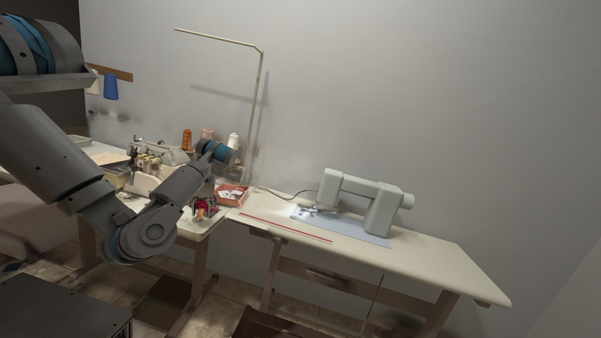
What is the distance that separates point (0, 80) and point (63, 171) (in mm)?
145

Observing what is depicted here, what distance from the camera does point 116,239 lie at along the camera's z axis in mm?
290

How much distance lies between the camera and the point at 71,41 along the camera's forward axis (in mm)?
336

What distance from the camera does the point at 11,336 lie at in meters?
0.68

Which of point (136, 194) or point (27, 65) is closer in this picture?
point (27, 65)

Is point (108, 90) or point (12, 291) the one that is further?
point (108, 90)

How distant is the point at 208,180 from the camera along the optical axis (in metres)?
0.69

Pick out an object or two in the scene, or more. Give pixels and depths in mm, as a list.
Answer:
- thread stand (257, 82): 1027 mm
- blue thread cone (109, 90): 1178 mm

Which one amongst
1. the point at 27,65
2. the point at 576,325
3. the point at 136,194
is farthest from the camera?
the point at 576,325

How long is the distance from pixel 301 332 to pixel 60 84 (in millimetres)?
983

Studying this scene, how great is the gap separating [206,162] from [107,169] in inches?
24.55

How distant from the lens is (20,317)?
738 mm

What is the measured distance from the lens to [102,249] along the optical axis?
32.5 cm

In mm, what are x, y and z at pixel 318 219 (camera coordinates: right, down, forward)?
(90, 259, 1026)

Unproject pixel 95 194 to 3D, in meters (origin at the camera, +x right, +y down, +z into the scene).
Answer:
(-0.299, 0.037, 0.292)

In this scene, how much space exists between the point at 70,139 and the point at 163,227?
188mm

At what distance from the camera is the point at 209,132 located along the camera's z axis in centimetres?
109.8

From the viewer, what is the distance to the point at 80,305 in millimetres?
815
